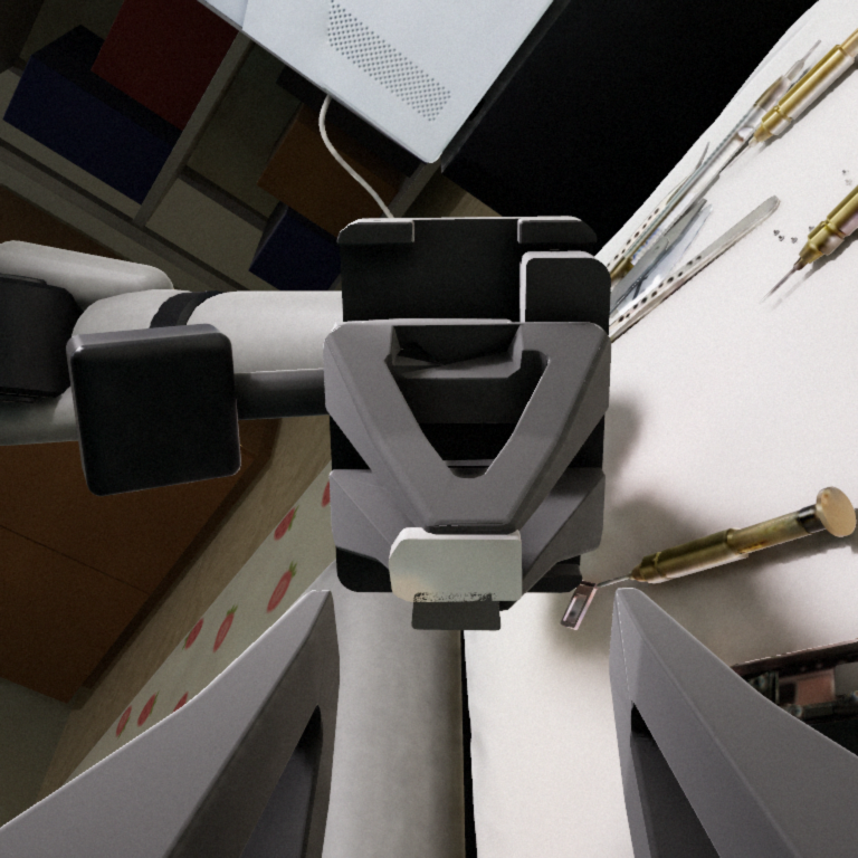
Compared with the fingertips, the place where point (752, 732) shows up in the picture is lower.
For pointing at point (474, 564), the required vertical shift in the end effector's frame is down.
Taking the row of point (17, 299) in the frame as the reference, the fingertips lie below it.
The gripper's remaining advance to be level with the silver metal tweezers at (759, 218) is 31.1cm.
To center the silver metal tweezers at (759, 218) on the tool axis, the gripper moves 13.4cm to the right and 3.2cm down.
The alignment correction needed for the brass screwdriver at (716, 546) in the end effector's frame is 8.8cm to the right and 10.3cm down.
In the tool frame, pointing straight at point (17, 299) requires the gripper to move down.
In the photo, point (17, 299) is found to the left of the gripper.
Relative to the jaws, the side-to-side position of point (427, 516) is 0.7cm to the left.
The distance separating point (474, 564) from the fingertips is 3.1cm.
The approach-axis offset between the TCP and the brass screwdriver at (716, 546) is 15.9cm.
